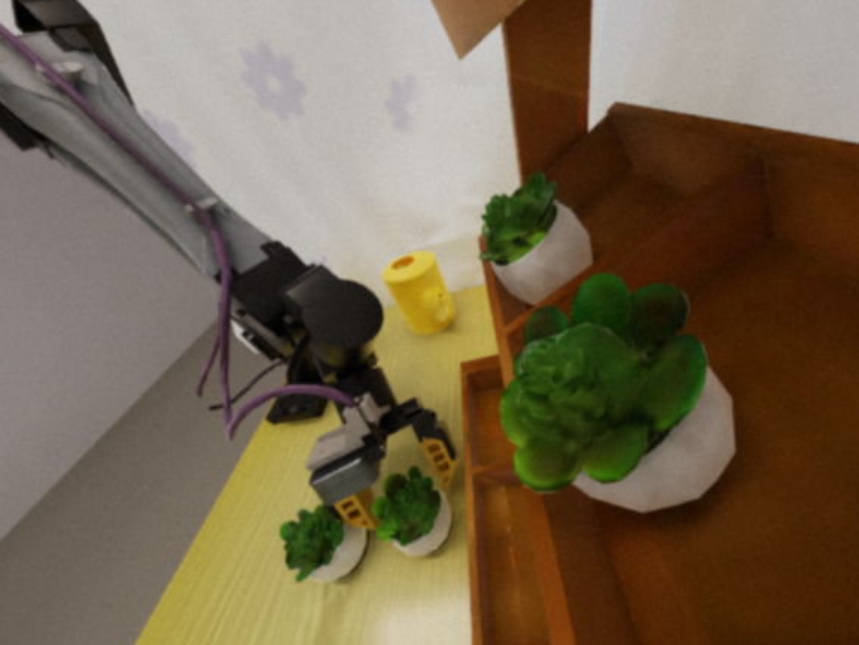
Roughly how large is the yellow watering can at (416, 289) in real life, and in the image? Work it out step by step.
True size ≈ 14.4 cm
Opposite edges: (403, 254), (432, 333)
Size in pixels = √((432 − 403)² + (333 − 254)²) = 84 px
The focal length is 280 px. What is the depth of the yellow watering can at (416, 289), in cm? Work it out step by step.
Distance = focal length × true size ÷ size in pixels = 280 × 14.4 ÷ 84 = 48.0 cm
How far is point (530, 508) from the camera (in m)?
0.091
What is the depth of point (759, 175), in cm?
10.0
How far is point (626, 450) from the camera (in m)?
0.062
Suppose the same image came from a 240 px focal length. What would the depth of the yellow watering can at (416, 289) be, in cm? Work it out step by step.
Distance = focal length × true size ÷ size in pixels = 240 × 14.4 ÷ 84 = 41.1 cm
